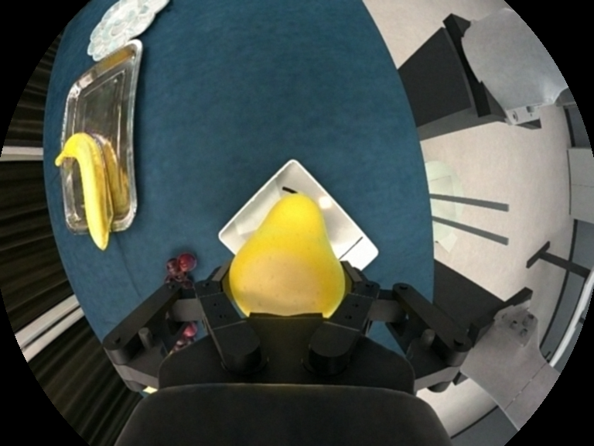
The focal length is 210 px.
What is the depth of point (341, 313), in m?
0.07
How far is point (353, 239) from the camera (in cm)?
19.1
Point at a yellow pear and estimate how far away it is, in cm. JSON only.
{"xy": [283, 251], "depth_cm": 10.7}
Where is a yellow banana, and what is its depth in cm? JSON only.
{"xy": [94, 177], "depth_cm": 15.9}
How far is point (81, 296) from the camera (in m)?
0.22
